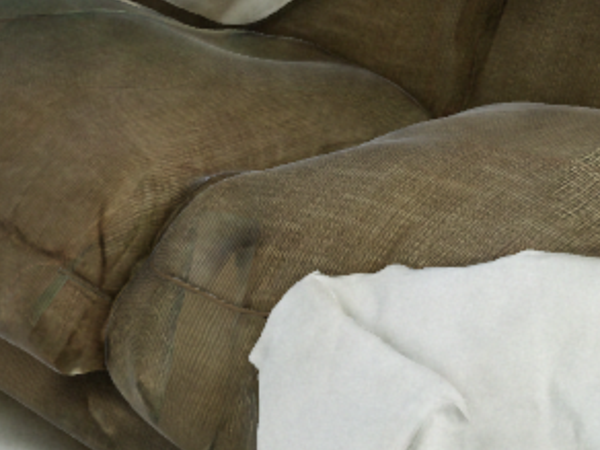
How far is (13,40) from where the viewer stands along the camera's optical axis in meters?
1.235

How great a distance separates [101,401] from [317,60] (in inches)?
18.97

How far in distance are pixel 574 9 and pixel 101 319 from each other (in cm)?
55.2

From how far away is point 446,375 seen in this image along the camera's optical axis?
2.630 ft

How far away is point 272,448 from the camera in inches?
34.01

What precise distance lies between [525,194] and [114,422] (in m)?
0.394

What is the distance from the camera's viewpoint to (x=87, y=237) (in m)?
1.009

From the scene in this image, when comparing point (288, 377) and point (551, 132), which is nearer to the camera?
point (288, 377)

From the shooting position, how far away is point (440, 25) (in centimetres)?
130.6

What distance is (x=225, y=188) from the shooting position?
1003 mm

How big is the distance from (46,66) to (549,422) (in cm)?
62.0

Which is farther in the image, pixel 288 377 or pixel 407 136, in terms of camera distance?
pixel 407 136

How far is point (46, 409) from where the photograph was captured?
3.648 ft

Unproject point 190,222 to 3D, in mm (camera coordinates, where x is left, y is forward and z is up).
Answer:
(87, 1001, 2)

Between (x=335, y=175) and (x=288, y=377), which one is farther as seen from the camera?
(x=335, y=175)

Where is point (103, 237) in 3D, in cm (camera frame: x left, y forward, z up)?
(15.5, 100.4, -1.0)

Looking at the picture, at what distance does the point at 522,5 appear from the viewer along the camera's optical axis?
49.97 inches

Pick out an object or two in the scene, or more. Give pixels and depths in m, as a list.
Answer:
- couch (79, 138): 1.076 m
- white cloth (416, 370): 0.801 m
